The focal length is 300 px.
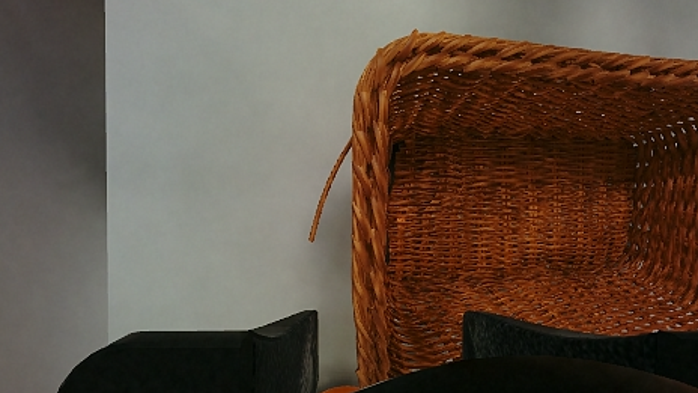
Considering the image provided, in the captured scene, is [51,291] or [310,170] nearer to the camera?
[310,170]

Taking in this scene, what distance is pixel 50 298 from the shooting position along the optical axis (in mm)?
299

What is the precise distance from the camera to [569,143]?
0.782ft

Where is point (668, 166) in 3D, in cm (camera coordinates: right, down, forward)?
(25.6, -2.4, 23.5)

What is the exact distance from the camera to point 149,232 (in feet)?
0.65

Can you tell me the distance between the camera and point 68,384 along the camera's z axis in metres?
0.04

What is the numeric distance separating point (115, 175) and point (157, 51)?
81mm

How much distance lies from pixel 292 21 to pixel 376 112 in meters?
0.12

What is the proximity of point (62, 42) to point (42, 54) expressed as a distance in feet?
0.19

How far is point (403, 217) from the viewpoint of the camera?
21.5 cm

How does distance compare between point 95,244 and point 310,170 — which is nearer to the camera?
point 310,170

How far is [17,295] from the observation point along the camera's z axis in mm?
267

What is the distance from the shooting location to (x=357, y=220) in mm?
128

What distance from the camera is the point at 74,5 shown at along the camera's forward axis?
46.1 centimetres

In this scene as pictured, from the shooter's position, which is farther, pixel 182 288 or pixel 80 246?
pixel 80 246

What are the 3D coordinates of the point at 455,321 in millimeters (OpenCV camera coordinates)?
(73, 85, 202)

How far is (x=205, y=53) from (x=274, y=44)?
0.143ft

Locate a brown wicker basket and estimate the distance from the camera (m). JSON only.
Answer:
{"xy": [683, 210], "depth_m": 0.232}
